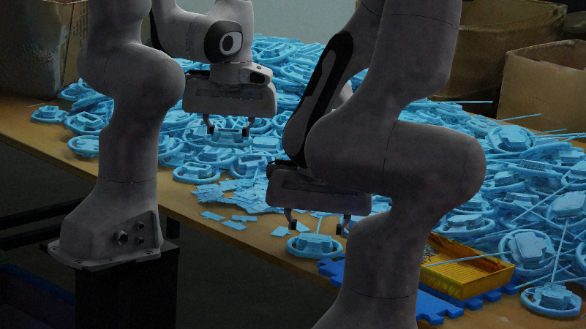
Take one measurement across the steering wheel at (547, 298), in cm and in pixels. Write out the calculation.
Physical size ~ 10.0 cm
Endpoints: (521, 293), (580, 305)
Apparent size = sqrt((580 - 521)**2 + (305 - 293)**2) = 60 px
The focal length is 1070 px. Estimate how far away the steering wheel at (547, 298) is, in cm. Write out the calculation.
Depth = focal length * physical size / apparent size = 1070 * 10.0 / 60 = 178.3 cm
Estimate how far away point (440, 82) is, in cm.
149.6
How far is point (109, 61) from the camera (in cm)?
190.6
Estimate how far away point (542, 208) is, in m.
2.05
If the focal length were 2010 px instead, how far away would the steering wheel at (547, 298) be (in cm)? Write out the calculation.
Depth = focal length * physical size / apparent size = 2010 * 10.0 / 60 = 335.0 cm
